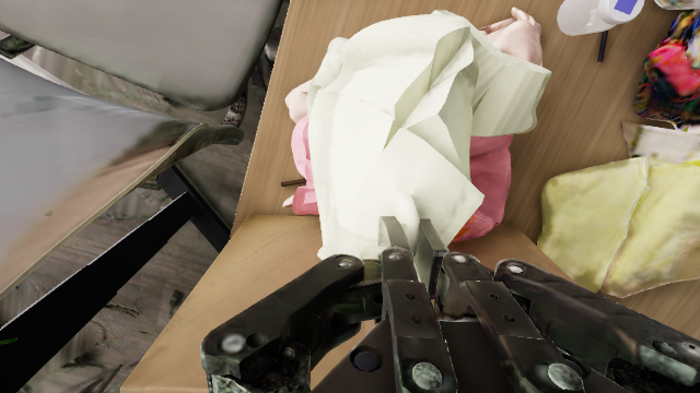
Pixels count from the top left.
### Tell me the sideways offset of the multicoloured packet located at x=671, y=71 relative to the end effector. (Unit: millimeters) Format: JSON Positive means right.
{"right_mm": 298}

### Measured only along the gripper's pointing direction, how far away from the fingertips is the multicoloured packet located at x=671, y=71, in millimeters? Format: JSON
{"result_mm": 223}

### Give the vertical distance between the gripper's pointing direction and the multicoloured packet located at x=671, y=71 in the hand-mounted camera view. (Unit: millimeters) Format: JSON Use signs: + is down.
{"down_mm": -82}

